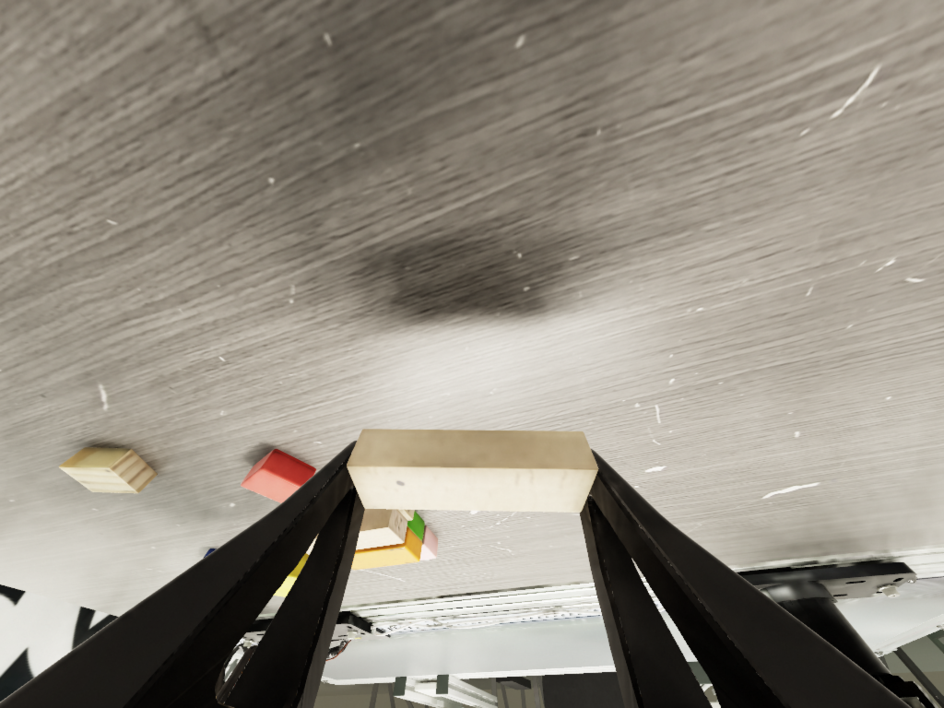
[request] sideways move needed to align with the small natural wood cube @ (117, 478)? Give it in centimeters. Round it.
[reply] Lining my fingers up with the small natural wood cube @ (117, 478) takes a sideways move of 22 cm to the left.
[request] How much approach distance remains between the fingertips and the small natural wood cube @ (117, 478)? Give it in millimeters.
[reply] The small natural wood cube @ (117, 478) lies ahead of the gripper tips, along the gripper axis, by 34 mm.
